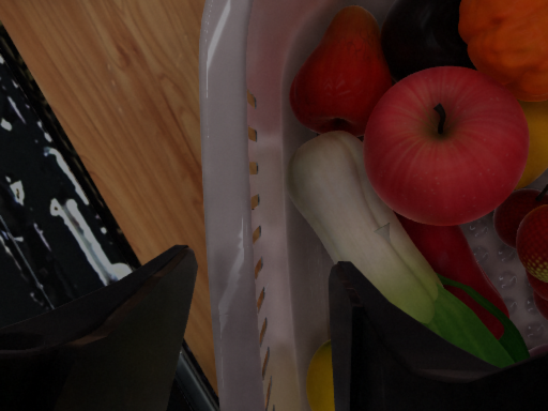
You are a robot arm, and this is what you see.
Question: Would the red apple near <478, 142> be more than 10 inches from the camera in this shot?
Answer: no

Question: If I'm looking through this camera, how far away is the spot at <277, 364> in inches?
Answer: 8.8

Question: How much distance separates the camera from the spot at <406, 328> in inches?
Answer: 3.6

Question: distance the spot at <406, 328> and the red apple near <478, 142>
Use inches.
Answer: 5.5

